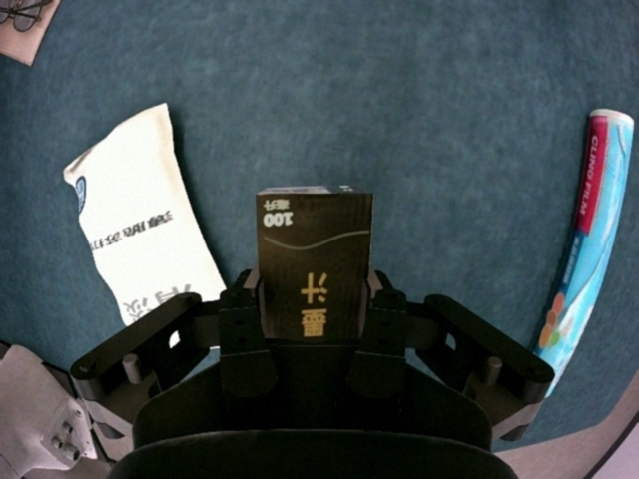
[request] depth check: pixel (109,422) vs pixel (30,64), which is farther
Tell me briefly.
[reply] pixel (30,64)
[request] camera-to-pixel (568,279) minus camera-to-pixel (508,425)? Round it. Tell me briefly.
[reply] Around 16 centimeters deeper.
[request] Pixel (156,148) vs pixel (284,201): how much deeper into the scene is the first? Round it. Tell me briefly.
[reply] The gap is 7 centimeters.
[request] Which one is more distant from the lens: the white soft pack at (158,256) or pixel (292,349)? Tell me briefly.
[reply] The more distant is the white soft pack at (158,256).
